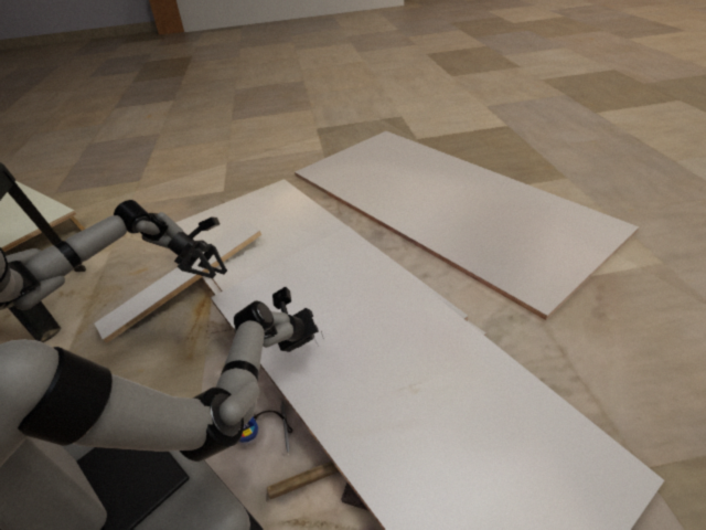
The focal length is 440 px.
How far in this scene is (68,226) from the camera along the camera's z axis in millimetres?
1900

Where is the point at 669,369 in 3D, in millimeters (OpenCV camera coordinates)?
(818, 270, 1138)

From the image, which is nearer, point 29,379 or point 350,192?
point 29,379

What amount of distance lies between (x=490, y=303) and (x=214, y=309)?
2.896 ft

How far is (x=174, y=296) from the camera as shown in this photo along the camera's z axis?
150.3 centimetres

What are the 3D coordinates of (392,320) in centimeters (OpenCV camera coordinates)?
(10.8, 15.3, 121.0)

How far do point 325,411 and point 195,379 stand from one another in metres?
0.43

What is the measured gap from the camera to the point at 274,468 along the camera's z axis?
1019 mm

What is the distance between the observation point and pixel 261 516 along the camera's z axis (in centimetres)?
94.2

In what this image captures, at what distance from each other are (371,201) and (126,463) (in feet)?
4.21

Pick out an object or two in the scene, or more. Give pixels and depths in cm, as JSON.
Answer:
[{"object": "wooden handle", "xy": [324, 469], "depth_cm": 98.3}, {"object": "white board", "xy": [564, 248], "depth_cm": 150.1}, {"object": "blue tape measure", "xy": [252, 426], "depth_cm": 107.0}, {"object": "narrow white plank", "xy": [150, 294], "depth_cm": 143.8}]

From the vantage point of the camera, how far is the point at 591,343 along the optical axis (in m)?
1.22

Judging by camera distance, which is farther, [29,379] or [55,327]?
[55,327]

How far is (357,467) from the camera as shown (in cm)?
93.7

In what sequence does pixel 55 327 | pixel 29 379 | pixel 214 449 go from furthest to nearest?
pixel 55 327, pixel 214 449, pixel 29 379

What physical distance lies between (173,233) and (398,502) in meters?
0.82

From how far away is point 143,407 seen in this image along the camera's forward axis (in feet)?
1.68

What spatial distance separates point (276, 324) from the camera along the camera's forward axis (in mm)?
974
